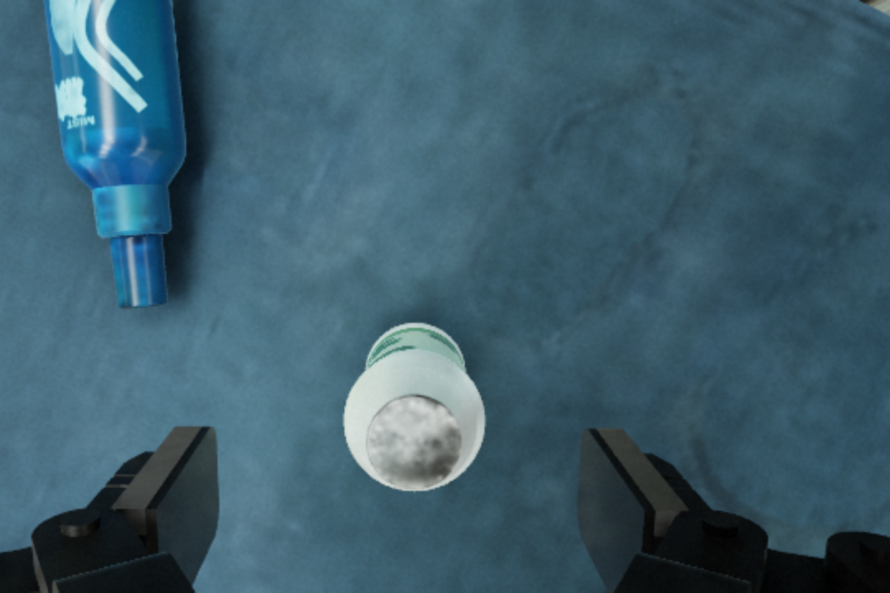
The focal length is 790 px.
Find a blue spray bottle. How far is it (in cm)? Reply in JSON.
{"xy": [135, 88], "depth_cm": 25.7}
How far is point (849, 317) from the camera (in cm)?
29.8
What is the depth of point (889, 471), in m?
0.303
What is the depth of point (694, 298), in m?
0.298
